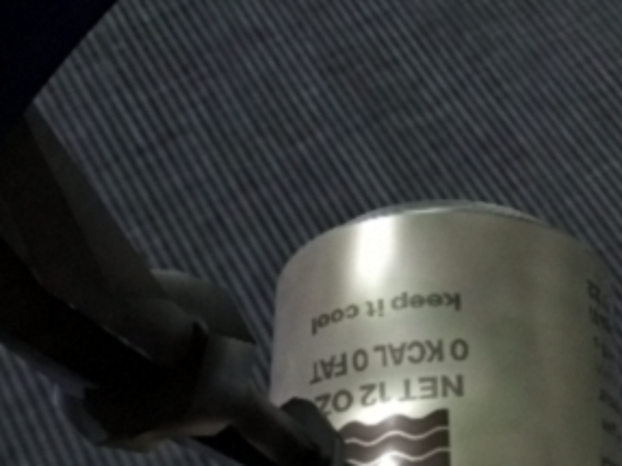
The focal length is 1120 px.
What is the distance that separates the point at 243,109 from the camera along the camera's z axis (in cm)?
30.6

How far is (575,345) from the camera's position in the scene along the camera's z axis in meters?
0.184

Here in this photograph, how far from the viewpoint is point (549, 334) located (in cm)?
18.2

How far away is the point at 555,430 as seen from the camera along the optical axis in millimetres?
172

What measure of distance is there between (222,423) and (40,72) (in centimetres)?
2.8

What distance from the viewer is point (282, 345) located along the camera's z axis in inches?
7.85

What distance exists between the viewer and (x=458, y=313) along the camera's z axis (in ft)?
0.594

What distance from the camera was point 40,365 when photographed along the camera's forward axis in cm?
3.9

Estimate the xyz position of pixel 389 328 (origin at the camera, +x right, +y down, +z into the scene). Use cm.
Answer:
(1.3, 1.6, 18.3)

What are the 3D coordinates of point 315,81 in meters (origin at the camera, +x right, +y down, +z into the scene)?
(0.002, -0.042, 0.310)

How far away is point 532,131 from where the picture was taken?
295mm

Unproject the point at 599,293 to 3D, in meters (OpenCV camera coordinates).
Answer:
(0.052, 0.011, 0.196)

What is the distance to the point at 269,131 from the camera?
0.991 feet
